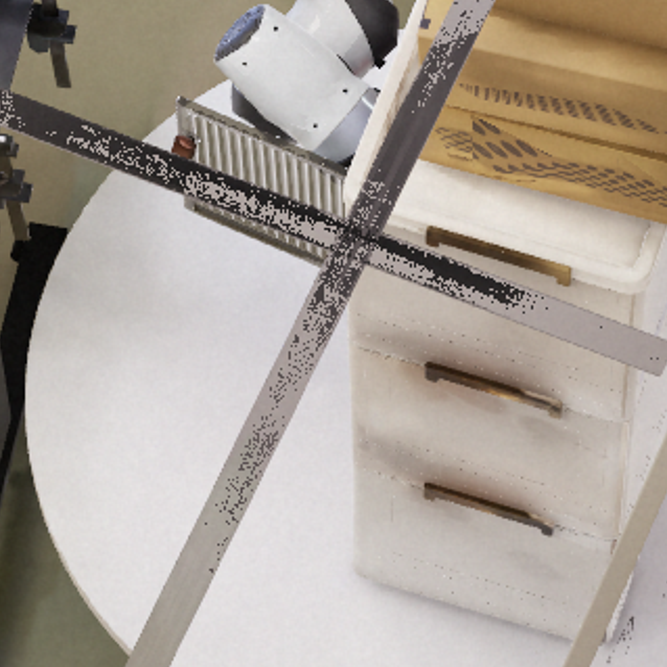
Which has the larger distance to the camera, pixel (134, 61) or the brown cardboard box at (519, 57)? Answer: Pixel (134, 61).
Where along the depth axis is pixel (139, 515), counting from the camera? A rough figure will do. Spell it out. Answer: Four hundred seventy-seven centimetres.
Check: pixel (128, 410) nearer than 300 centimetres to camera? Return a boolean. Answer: False
